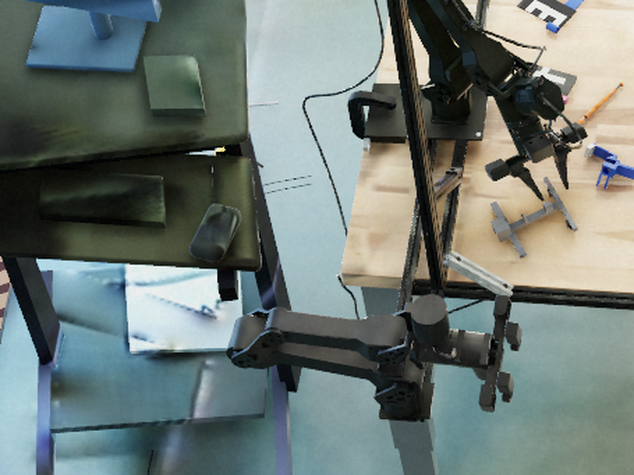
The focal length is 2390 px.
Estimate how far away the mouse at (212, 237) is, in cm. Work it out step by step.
Real size ~ 10.4 cm
Edge pixels: (202, 258), (228, 207)
Size in pixels = sqrt((228 - 202)**2 + (258 - 207)**2) = 57 px
Depth = focal length * real size / size in pixels = 2390 * 10.4 / 57 = 436.1 cm
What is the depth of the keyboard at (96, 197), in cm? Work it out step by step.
Real size ~ 22.6 cm
Edge pixels: (40, 193), (164, 202)
Size in pixels = sqrt((164 - 40)**2 + (202 - 193)**2) = 124 px
Depth = focal length * real size / size in pixels = 2390 * 22.6 / 124 = 435.6 cm
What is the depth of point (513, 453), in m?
4.779
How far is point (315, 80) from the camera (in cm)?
539.9
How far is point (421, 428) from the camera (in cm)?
457.0
